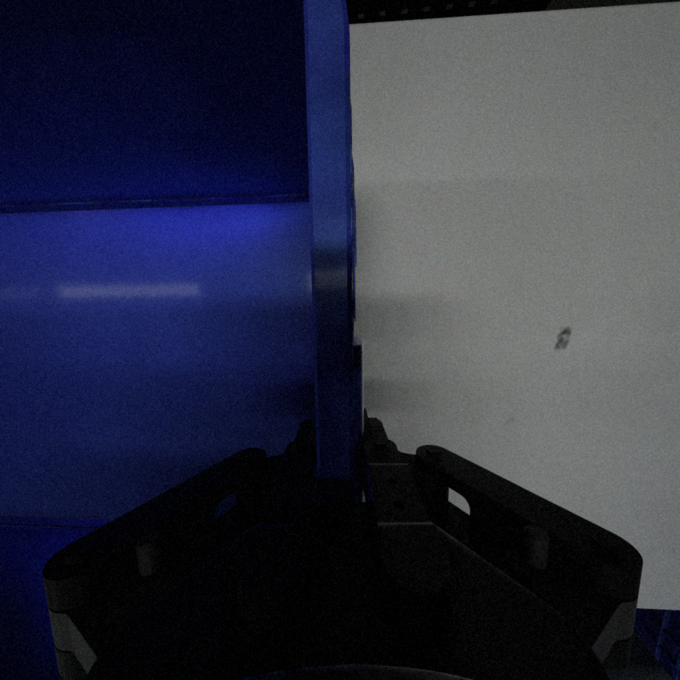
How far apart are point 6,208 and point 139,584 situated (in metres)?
0.336

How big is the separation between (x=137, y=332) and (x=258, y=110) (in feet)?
0.700

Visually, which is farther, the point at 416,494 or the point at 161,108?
the point at 161,108

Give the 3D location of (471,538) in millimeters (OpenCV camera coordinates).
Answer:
(39, 59, 88)

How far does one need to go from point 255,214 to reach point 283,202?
0.025 meters

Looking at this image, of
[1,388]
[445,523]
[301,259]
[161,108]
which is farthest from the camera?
[1,388]

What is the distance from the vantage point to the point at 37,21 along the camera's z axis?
0.086 metres

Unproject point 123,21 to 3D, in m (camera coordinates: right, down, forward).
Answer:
(-0.063, -0.093, 0.086)

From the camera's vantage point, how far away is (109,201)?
23.5cm

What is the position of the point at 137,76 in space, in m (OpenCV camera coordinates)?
(-0.073, -0.095, 0.107)

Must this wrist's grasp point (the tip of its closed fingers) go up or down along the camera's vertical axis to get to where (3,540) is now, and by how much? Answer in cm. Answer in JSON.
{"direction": "down", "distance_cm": 13.6}

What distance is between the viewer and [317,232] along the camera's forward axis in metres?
0.075

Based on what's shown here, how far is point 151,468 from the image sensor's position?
0.276 m

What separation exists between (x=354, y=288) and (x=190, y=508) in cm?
11.2

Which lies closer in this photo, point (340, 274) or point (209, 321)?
point (340, 274)

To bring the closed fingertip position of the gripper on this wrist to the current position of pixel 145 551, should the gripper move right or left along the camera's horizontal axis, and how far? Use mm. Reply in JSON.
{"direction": "left", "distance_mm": 44}

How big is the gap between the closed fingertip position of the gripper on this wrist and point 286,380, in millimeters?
115

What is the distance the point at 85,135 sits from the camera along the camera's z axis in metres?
0.145

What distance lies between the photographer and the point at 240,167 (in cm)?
18.2

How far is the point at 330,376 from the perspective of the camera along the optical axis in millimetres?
80

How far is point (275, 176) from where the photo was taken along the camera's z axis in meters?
0.196

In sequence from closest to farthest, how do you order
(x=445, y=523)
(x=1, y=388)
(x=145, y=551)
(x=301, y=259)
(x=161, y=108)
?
(x=145, y=551), (x=445, y=523), (x=161, y=108), (x=301, y=259), (x=1, y=388)

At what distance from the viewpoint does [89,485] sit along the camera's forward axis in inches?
11.14

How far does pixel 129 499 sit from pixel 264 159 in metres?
0.321

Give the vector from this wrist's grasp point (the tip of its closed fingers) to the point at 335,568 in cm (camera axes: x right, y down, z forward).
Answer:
(-0.1, 0.1, -8.8)

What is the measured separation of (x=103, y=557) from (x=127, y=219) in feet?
0.865
